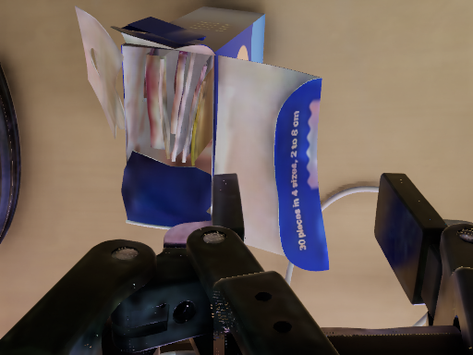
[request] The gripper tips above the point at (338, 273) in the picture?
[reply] yes
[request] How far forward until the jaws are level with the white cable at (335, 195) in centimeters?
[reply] about 12.6cm
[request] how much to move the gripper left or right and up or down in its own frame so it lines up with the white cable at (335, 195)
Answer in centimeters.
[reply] right: 4.0cm / down: 5.8cm
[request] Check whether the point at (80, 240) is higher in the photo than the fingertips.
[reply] no
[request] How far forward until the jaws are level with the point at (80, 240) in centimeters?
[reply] about 17.3cm
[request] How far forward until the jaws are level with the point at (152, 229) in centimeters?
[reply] about 15.9cm
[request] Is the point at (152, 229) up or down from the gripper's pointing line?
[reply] down
